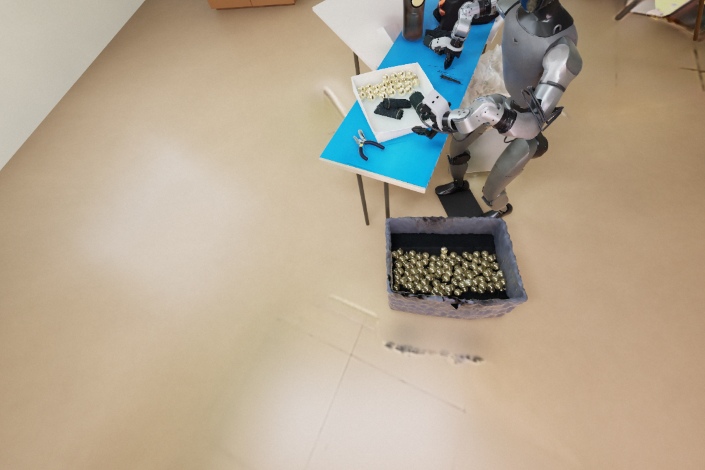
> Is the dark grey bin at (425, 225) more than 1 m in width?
No
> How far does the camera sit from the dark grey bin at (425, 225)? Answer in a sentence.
Its depth is about 1.43 m.
